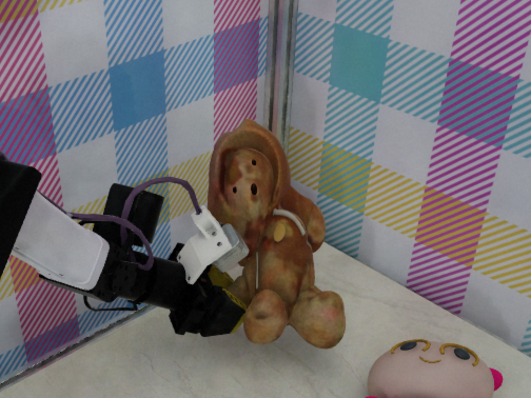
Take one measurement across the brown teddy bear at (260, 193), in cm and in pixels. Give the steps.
Physical span ≈ 25.2 cm
Edge pixels: (244, 120), (291, 326)
Span in the image = sqrt((291 - 244)^2 + (326 - 120)^2) = 211 px
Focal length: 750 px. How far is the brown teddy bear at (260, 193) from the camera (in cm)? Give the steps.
Depth = focal length * physical span / span in the image = 750 * 25.2 / 211 = 89.6 cm
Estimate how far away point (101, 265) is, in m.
0.748
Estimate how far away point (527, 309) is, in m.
0.939
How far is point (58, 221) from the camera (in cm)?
67.1
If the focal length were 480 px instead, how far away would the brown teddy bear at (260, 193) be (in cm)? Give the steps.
Depth = focal length * physical span / span in the image = 480 * 25.2 / 211 = 57.3 cm
